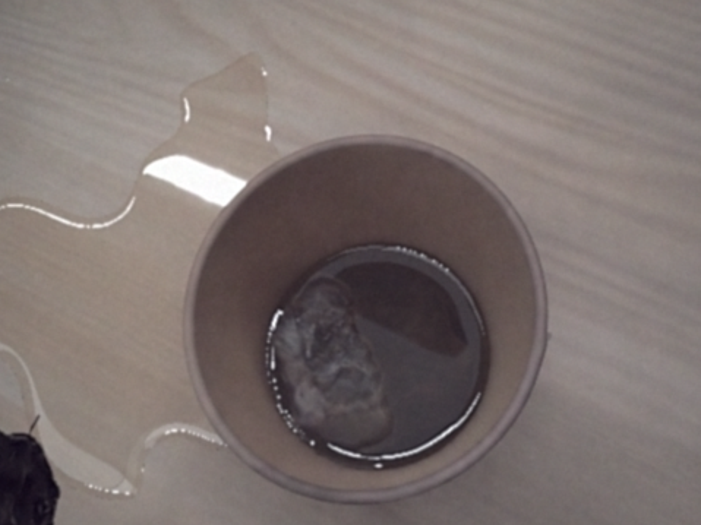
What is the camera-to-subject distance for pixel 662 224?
22.5 centimetres

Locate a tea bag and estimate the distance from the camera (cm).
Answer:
(350, 410), 18.5 cm

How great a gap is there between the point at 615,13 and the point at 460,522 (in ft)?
0.580

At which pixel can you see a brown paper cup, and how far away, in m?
[441,331], 0.190 m

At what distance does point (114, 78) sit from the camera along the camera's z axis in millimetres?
260

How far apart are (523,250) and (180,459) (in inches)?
5.09

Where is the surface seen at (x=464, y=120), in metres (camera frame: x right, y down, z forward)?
(0.038, -0.048, 0.242)

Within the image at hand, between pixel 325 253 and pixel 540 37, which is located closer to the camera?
pixel 325 253

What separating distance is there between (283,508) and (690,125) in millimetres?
176

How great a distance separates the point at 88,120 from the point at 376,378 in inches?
5.69

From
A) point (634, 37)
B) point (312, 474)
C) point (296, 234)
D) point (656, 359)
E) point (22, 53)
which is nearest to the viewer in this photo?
point (312, 474)

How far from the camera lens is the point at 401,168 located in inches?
6.27

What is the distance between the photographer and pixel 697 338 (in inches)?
8.40

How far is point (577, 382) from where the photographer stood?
0.213 metres

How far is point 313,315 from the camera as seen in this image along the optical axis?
192 millimetres

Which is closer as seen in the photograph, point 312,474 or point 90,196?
point 312,474

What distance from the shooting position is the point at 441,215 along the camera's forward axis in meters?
0.172

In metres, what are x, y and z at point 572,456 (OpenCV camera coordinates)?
(0.064, 0.056, 0.207)

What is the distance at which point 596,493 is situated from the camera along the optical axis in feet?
0.667
